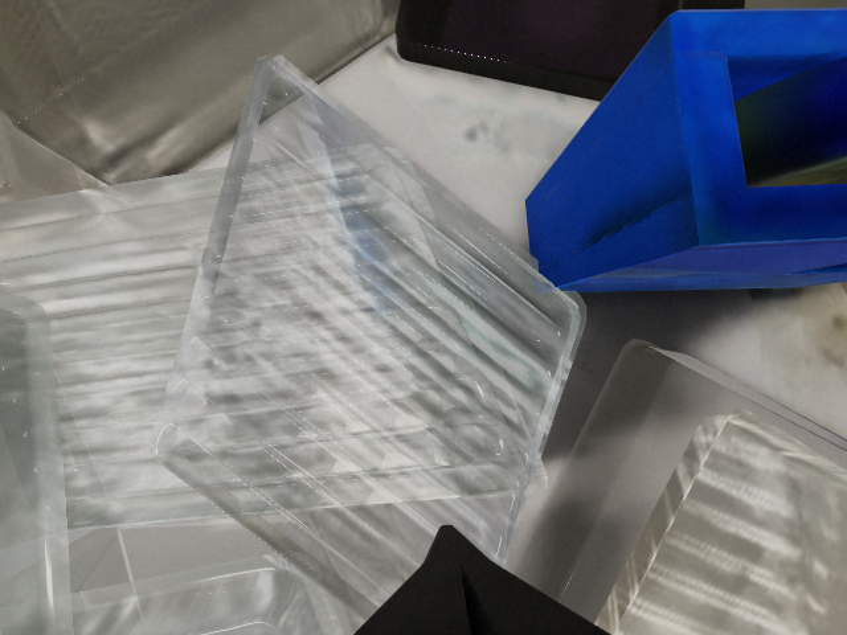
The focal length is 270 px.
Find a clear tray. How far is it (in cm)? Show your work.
Position in the image: (295, 228)
Opposite edges: (205, 247), (527, 496)
Apparent size = sqrt((527 - 205)^2 + (496 - 247)^2) = 407 px
Physical size ≈ 15.1 cm
Distance = focal length * physical size / apparent size = 270 * 15.1 / 407 = 10.0 cm
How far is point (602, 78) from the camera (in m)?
0.129
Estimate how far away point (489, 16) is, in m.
0.133
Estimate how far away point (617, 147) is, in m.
0.069
